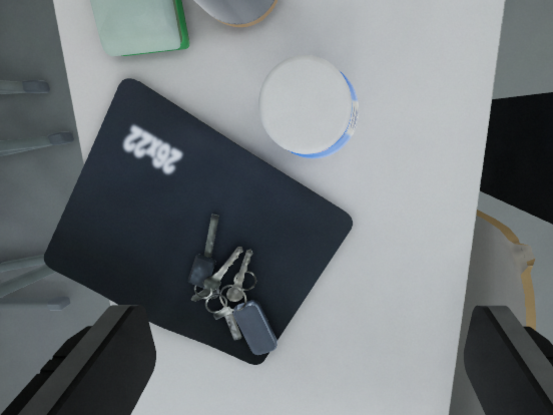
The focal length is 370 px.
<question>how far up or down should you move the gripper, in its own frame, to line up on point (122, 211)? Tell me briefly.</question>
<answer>It's 77mm down.</answer>
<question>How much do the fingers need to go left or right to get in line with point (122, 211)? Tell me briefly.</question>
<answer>Just about 201mm left.</answer>
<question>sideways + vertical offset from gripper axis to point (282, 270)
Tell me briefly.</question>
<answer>You'd move 39mm left and 142mm down.</answer>
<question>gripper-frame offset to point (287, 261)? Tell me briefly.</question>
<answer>Move the gripper 33mm left, 132mm down and 266mm forward.</answer>
